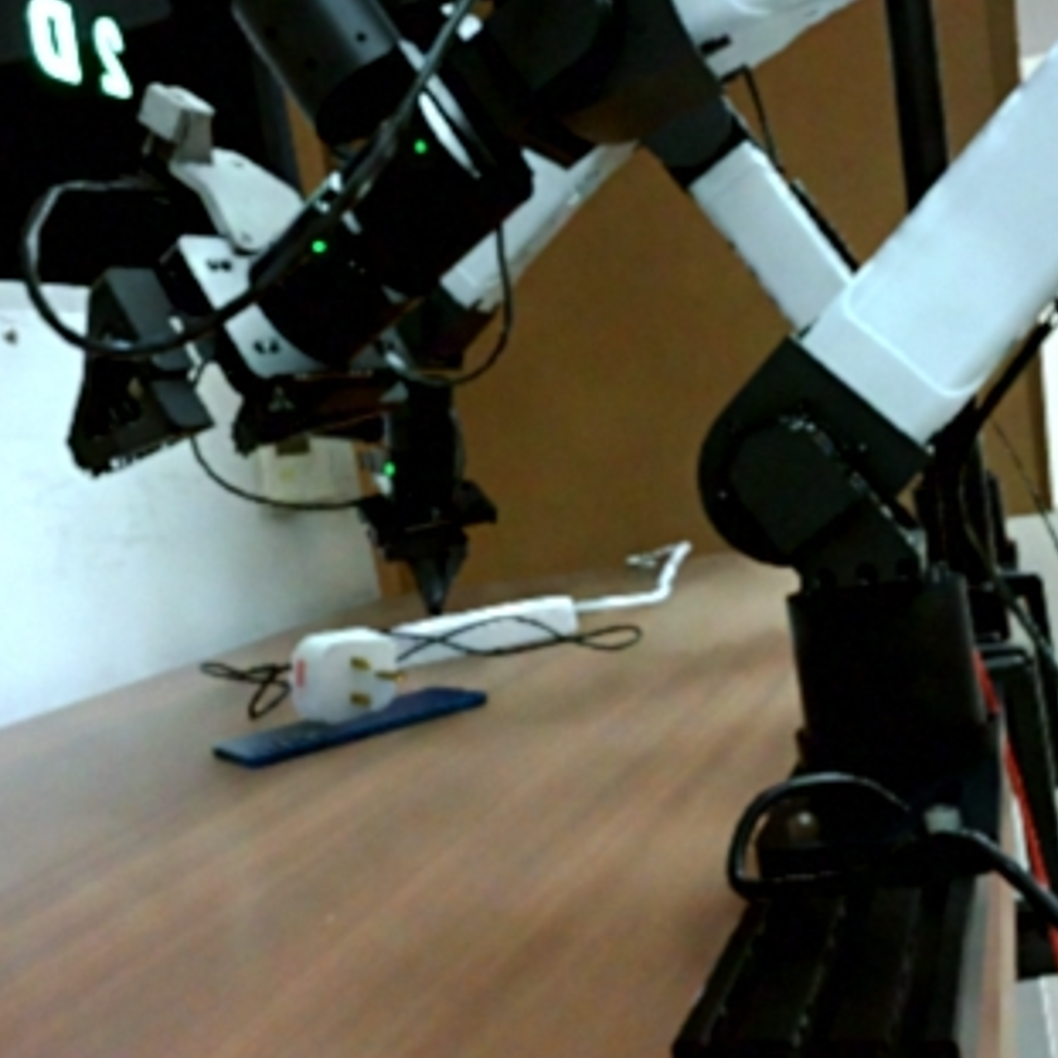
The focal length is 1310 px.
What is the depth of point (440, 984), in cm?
38.9
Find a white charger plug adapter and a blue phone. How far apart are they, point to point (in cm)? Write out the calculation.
White charger plug adapter: pixel (345, 678), depth ≈ 80.2 cm
Blue phone: pixel (297, 743), depth ≈ 76.0 cm
Offset across the image ≈ 3.6 cm
Depth offset = 80.2 - 76.0 = 4.2 cm
Distance = √(offset across the image² + depth offset²) = √(3.6² + 4.2²) = 5.5 cm
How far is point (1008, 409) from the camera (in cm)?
142.1
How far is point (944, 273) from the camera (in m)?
0.42
